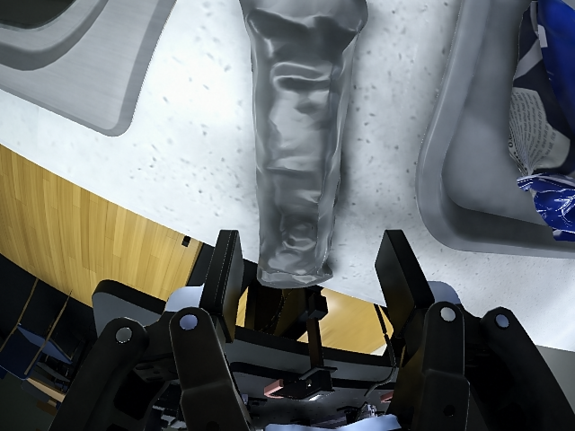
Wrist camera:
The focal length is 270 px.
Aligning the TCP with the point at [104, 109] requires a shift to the left.
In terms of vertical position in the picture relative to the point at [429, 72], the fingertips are further down.
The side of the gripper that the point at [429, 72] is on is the right.
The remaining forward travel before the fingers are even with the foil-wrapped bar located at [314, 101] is 1.2 cm.
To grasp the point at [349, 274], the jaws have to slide right.
